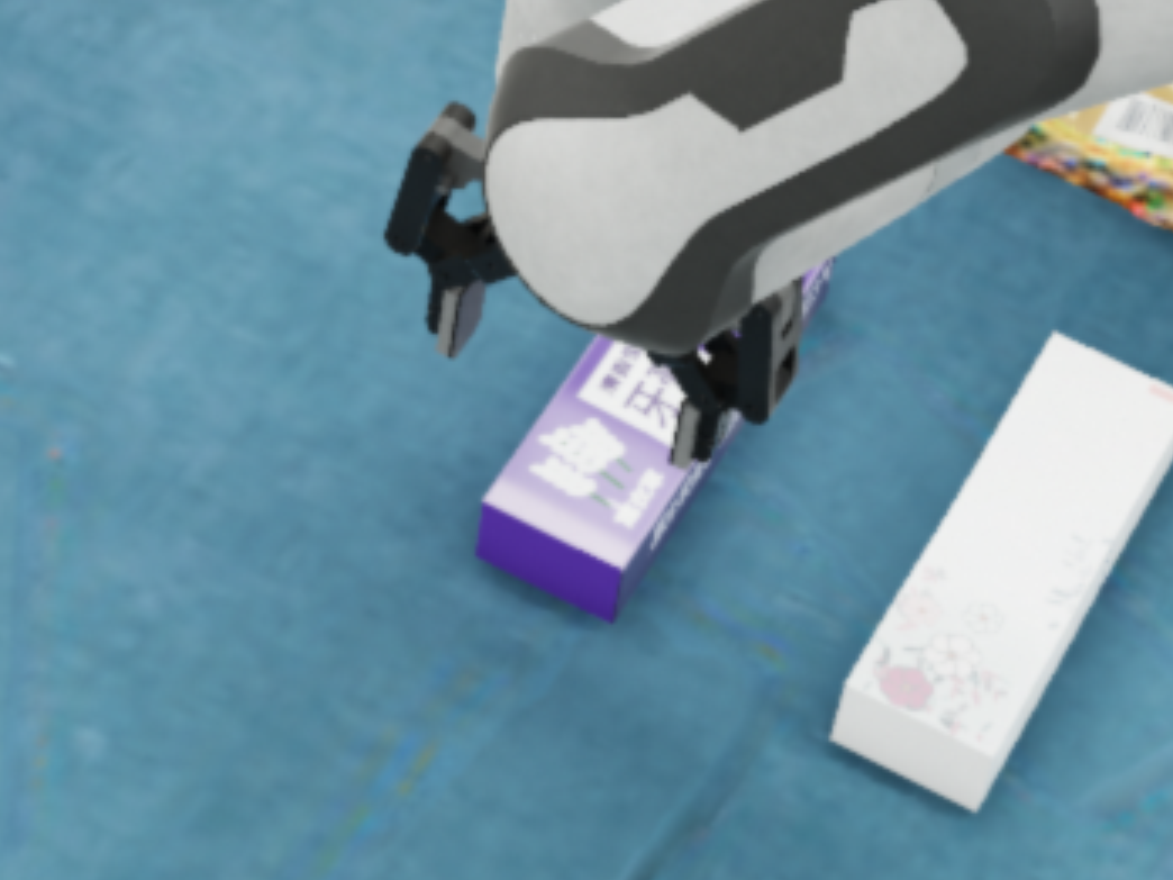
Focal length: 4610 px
the white box at <1023, 605> - width - 6 cm
distance from camera to the white box at <1023, 605> - 167 cm
